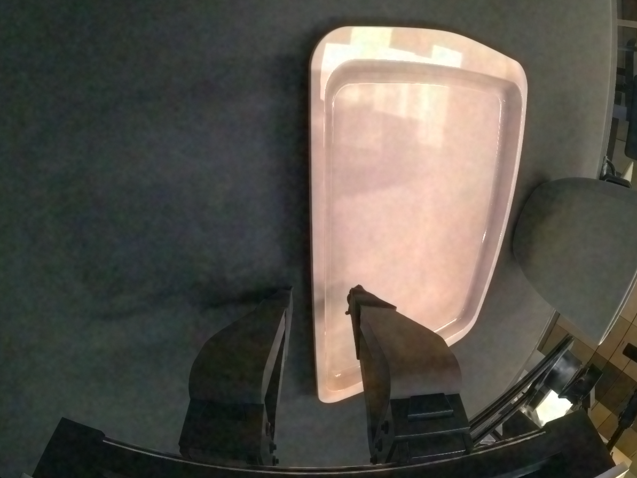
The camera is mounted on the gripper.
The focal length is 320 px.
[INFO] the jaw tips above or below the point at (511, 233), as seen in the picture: Below
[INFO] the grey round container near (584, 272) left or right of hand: Right
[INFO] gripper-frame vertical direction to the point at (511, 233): Down
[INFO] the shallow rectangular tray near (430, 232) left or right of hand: Right
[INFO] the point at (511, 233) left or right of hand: Right
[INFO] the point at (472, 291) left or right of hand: Right
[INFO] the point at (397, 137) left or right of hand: Right
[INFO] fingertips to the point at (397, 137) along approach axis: 1 inch
